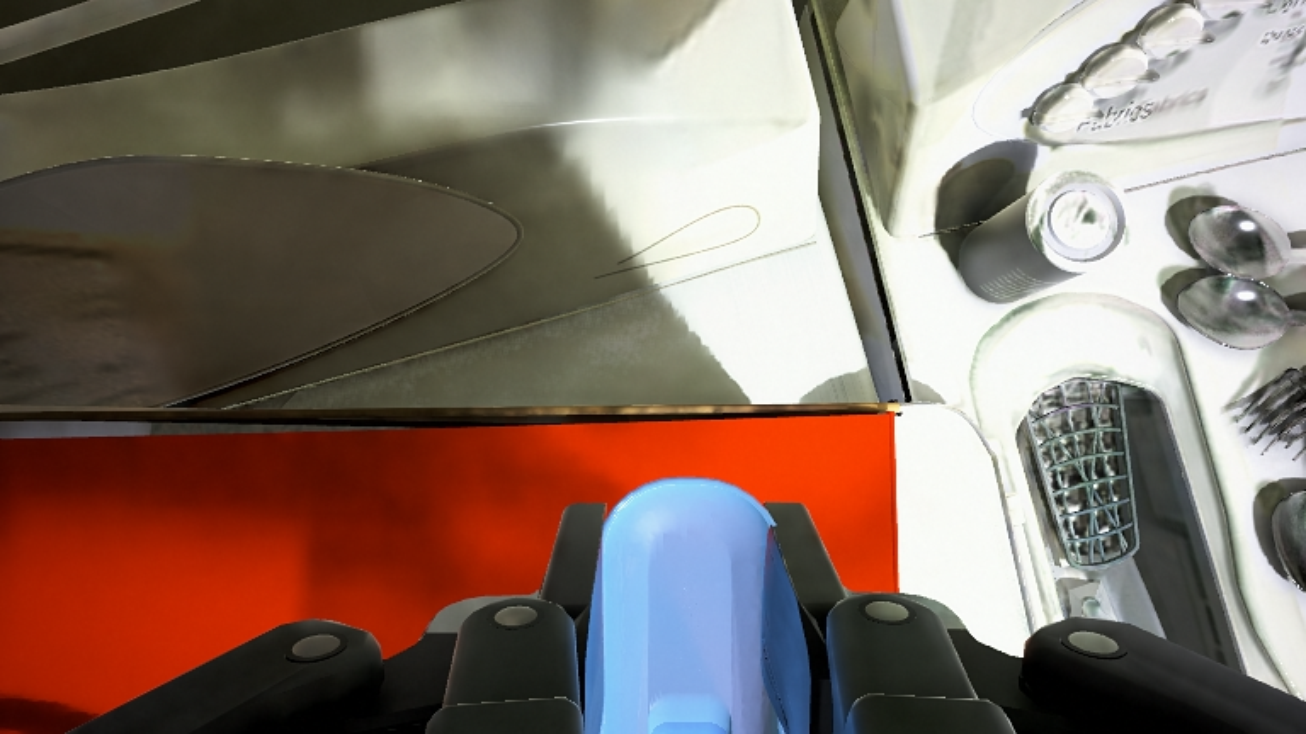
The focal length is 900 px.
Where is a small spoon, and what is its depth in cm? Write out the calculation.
Position in the image: (1225, 303)
Edge pixels: (1234, 348), (1246, 278)
Size in the image = √((1246 − 1234)² + (348 − 278)²) = 71 px
Real size ≈ 3.5 cm
Depth = focal length × real size ÷ size in the image = 900 × 3.5 ÷ 71 = 44.4 cm
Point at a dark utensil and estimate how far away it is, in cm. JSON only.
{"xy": [1298, 378], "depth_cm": 45.1}
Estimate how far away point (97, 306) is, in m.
0.377
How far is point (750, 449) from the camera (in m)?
0.184
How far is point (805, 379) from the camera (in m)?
0.458
